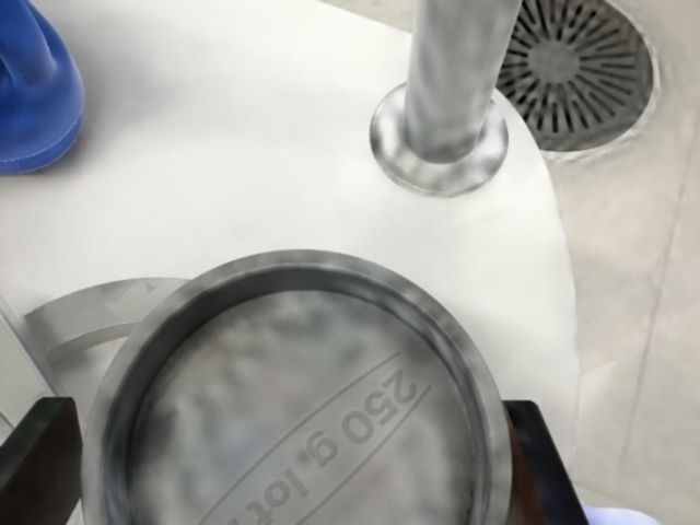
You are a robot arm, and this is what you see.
I'd like the distance from the camera to the spot at pixel 6,88. Answer in a sentence.

The spot at pixel 6,88 is at a depth of 0.178m.

Which is closer to the camera if you compare the spot at pixel 211,48 and the spot at pixel 544,439? Answer in a sentence.

Comparing the spot at pixel 211,48 with the spot at pixel 544,439, the nearer to the camera is the spot at pixel 544,439.

How far does the camera sit from the spot at pixel 242,459? Answer in a sentence.

From where the picture was taken, the spot at pixel 242,459 is about 0.114m away.

What distance is the spot at pixel 290,255 from the camera at? Answer in a sentence.

Along the camera's viewing axis, the spot at pixel 290,255 is 0.113m out.

What distance separates the spot at pixel 394,315 from the camera? Answer in a sentence.

The spot at pixel 394,315 has a depth from the camera of 0.121m.

Find the depth of the spot at pixel 131,276. Answer in a sentence.

In this image, the depth of the spot at pixel 131,276 is roughly 0.203m.

How far are the spot at pixel 6,88 and the spot at pixel 544,439 from each other? Answer in a sentence.

A straight line from the spot at pixel 6,88 to the spot at pixel 544,439 would be 0.159m long.

How far are the spot at pixel 131,276 and the spot at pixel 242,459 from each other? Answer in a sentence.

distance from the spot at pixel 131,276 to the spot at pixel 242,459 is roughly 0.105m

